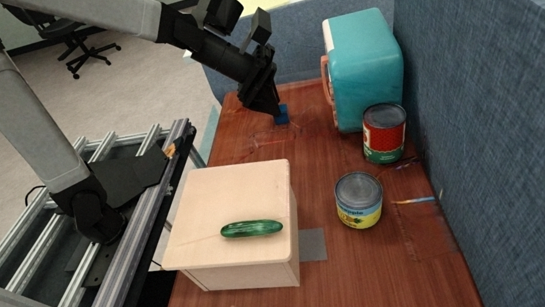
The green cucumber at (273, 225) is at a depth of 318 millimeters.
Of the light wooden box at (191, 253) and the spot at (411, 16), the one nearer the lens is the light wooden box at (191, 253).
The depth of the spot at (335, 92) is 473 millimeters.
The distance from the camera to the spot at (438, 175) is 415 millimeters.
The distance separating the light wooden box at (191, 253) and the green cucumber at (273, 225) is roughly 106 millimeters.
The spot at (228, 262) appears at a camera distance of 320 millimeters.
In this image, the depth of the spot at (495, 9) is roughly 230 millimeters.
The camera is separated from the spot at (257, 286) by 392 millimeters.
